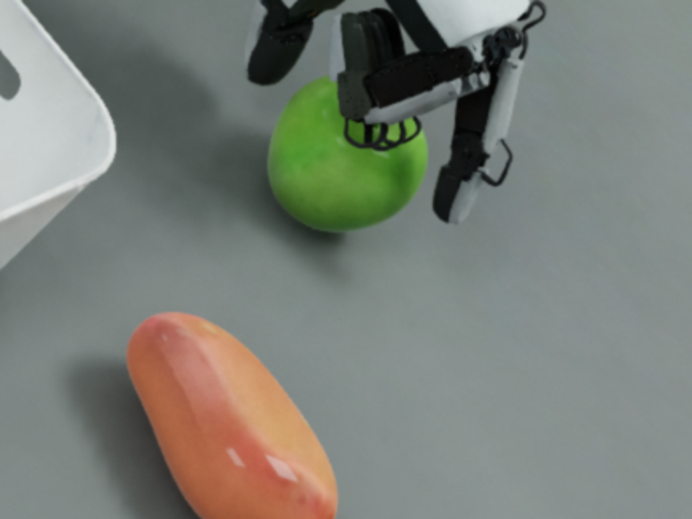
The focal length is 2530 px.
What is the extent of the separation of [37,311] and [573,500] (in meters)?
0.319

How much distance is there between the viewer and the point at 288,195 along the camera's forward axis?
4.288 ft

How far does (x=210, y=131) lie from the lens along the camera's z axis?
52.50 inches

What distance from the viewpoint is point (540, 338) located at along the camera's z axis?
1.395 metres

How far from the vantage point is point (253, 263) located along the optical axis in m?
1.285

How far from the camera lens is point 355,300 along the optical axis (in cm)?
131.6

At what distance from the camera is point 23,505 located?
1.085 m

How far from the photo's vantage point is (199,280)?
4.101 feet

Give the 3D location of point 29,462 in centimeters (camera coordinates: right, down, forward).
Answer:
(-13.7, 8.8, 110.3)

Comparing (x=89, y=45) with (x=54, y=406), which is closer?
(x=54, y=406)

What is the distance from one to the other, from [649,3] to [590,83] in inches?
5.68

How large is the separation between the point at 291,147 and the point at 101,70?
0.108m

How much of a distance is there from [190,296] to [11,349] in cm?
12.4

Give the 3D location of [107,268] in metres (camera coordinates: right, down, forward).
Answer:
(-0.114, 0.004, 1.215)

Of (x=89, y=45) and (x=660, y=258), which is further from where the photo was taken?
(x=660, y=258)

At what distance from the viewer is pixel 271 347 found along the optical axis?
1.251 metres

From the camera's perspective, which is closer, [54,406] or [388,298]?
[54,406]
